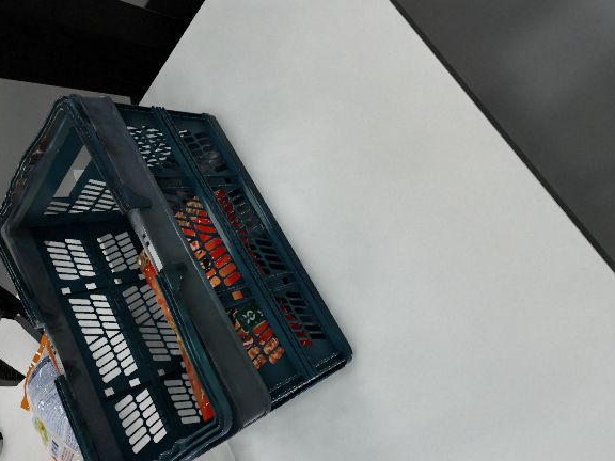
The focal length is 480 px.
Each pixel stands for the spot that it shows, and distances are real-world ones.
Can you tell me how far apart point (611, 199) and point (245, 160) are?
801 millimetres

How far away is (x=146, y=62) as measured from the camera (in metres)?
1.06

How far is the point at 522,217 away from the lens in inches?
13.81

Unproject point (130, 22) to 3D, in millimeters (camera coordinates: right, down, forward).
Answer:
(-388, -455, 1044)

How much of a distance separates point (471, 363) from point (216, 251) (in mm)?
246

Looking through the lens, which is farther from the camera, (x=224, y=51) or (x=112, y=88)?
(x=112, y=88)

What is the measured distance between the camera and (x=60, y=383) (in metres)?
0.43

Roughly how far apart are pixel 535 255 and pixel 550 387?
9.6cm

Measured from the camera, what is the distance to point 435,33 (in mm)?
1128

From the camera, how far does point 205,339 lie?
33.1 centimetres

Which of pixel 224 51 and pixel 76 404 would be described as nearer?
pixel 76 404

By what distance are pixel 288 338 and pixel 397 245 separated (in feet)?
0.39

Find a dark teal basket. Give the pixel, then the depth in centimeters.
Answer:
(108, 148), 37.9 centimeters

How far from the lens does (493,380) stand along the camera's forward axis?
372mm

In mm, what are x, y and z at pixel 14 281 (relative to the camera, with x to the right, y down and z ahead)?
(-292, 51, 471)

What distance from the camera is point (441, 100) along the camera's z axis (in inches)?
14.87

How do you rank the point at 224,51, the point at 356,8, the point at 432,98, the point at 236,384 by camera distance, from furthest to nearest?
the point at 224,51, the point at 356,8, the point at 432,98, the point at 236,384

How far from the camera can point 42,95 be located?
2.21 metres
